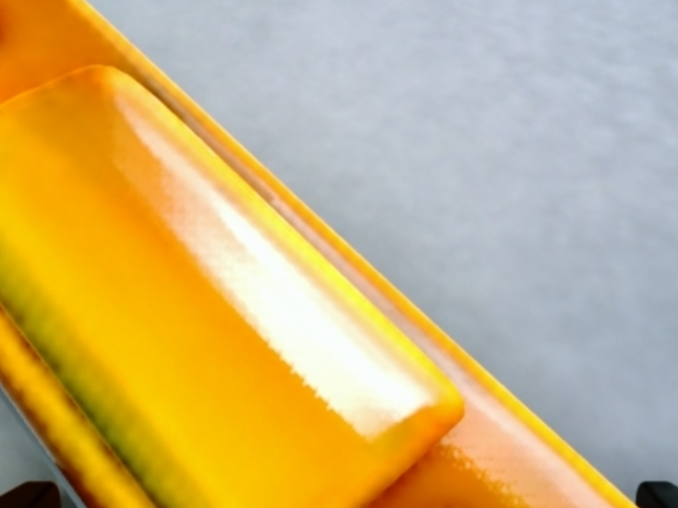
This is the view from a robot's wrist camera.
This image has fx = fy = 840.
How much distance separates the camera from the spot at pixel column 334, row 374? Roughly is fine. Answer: About 4 inches from the camera.
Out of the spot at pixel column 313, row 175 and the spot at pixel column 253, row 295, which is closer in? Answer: The spot at pixel column 253, row 295 is nearer.
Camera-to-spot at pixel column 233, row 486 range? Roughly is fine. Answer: Estimated at 3 inches.
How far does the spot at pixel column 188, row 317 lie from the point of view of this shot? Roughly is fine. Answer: Estimated at 4 inches.
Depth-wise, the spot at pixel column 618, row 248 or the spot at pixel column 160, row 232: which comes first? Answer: The spot at pixel column 160, row 232 is the nearer one.
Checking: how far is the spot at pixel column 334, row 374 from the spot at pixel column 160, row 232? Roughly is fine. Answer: Around 1 inch, point to point.
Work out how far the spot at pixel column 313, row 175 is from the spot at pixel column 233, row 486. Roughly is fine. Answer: Somewhere around 4 inches.
